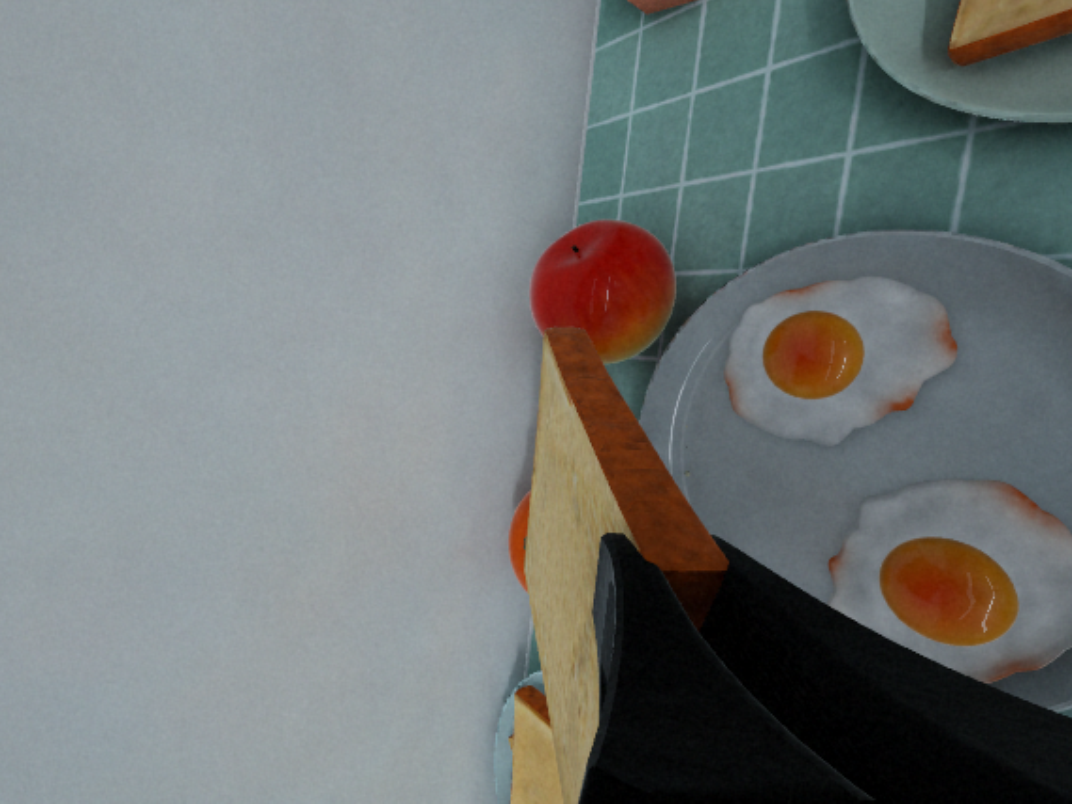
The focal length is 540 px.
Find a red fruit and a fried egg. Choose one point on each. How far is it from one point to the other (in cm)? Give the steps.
Red fruit: at (594, 268), depth ≈ 25.2 cm
Fried egg: at (843, 330), depth ≈ 21.6 cm
Gap across the image ≈ 9.7 cm
Depth gap = 25.2 − 21.6 = 3.6 cm
Total distance = √(gap across the image² + depth gap²) = √(9.7² + 3.6²) = 10.3 cm
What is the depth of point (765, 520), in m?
0.252
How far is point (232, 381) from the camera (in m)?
0.243
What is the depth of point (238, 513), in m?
0.252
